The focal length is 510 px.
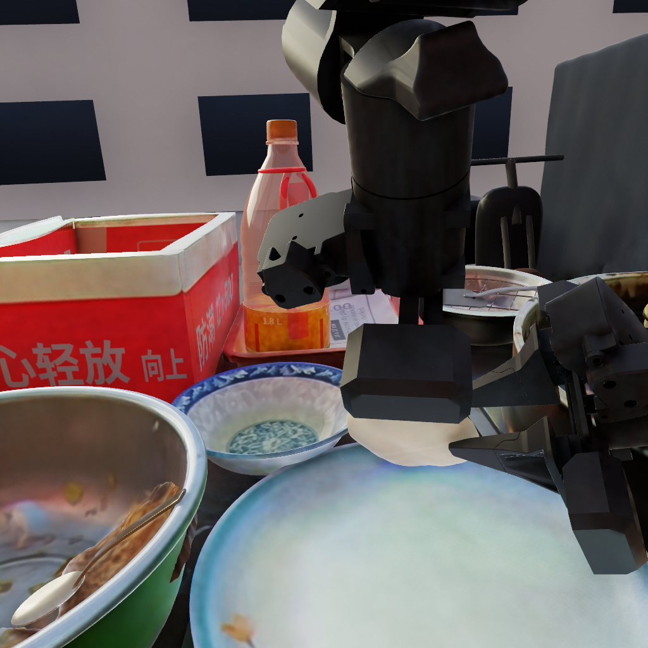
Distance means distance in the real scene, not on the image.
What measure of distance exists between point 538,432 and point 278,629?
7.27 inches

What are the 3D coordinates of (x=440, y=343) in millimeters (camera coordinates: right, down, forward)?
(55, 9, 243)

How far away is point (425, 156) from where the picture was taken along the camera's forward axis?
0.213 m

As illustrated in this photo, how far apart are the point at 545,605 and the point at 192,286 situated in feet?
1.350

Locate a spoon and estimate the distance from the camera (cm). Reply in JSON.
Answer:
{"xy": [67, 585], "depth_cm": 29.5}

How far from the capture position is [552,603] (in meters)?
0.294

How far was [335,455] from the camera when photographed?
1.354 ft

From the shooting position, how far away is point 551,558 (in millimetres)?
324

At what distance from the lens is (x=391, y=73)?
0.188m

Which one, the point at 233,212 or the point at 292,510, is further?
the point at 233,212

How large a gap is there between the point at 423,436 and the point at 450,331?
127 mm

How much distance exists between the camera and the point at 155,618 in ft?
0.813

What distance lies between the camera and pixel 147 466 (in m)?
0.365

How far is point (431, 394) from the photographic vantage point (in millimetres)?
230

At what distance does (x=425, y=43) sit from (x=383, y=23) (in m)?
0.075

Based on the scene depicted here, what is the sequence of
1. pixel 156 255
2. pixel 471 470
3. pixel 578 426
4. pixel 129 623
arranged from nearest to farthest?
pixel 129 623
pixel 578 426
pixel 471 470
pixel 156 255

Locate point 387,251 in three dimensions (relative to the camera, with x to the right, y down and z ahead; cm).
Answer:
(3.2, -3.6, 25.6)

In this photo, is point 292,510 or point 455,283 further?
point 292,510

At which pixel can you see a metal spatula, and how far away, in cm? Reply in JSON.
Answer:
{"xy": [454, 298], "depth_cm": 72.9}
